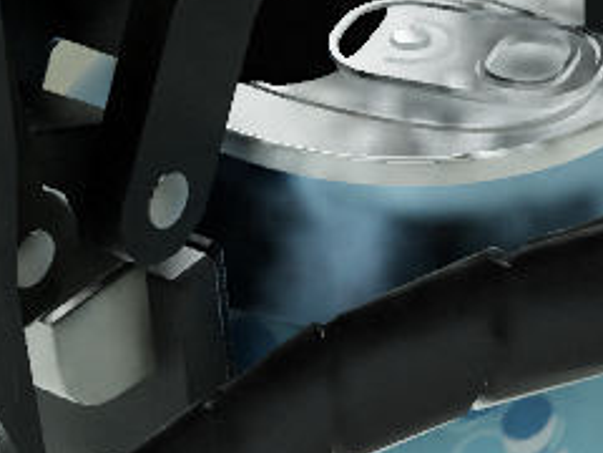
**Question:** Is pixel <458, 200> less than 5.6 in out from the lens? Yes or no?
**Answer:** No

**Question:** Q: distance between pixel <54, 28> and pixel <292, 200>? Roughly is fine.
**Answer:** About 1 in

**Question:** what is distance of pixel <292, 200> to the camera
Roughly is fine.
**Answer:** About 9 in

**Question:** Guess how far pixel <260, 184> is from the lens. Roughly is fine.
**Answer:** About 9 in

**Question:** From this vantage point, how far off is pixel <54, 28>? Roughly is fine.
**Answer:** About 9 in

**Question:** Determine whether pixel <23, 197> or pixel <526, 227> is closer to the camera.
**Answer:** Pixel <23, 197>

